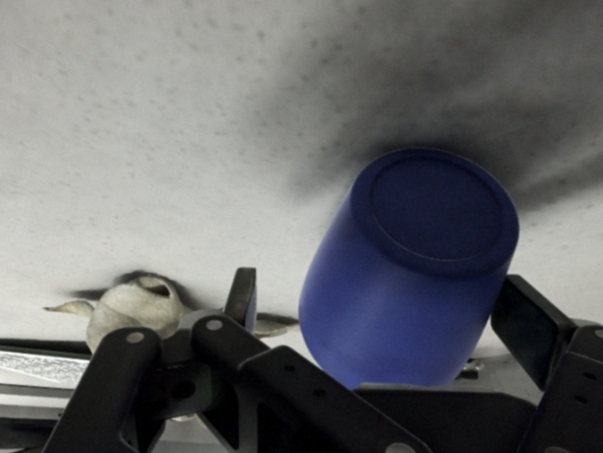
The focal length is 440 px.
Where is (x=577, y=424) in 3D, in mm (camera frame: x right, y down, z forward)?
(48, 34, 78)

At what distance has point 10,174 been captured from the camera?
6.76 inches

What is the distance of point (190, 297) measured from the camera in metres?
0.318

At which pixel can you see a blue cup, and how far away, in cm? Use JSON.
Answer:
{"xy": [386, 305], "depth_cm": 13.4}

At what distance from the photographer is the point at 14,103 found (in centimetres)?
13.4

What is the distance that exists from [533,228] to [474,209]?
8.7cm

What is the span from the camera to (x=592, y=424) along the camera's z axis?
78mm

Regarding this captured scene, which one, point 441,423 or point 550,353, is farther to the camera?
point 550,353

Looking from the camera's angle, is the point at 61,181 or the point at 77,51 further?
the point at 61,181

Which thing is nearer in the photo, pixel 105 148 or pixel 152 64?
pixel 152 64

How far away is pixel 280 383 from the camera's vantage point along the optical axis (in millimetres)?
85

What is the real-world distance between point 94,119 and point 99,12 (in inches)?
1.73

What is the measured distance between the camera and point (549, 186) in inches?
6.74

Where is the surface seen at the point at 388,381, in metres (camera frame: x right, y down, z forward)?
(0.032, 0.057, 0.162)

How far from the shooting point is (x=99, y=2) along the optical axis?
0.102 m

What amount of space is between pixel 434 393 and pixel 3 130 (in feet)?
0.509

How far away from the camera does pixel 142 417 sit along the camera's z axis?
10.6cm
